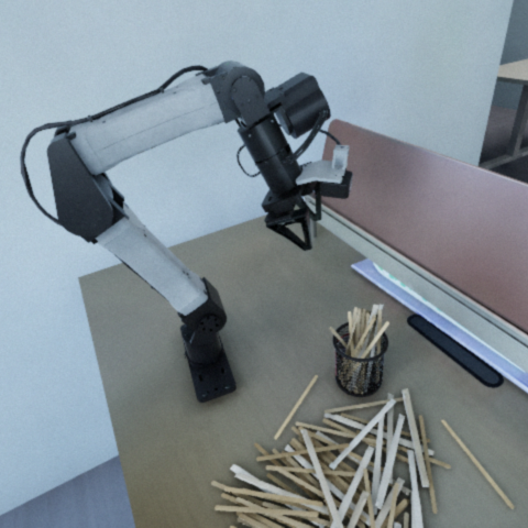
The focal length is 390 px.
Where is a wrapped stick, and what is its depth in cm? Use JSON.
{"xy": [375, 485], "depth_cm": 54.2}
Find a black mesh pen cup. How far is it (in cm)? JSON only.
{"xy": [371, 391], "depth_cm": 67.4}
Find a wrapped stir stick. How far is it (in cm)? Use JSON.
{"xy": [348, 501], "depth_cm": 52.2}
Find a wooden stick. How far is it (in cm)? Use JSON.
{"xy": [243, 508], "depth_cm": 52.8}
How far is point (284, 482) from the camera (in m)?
0.563
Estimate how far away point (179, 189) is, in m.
1.055
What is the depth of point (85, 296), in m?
0.958
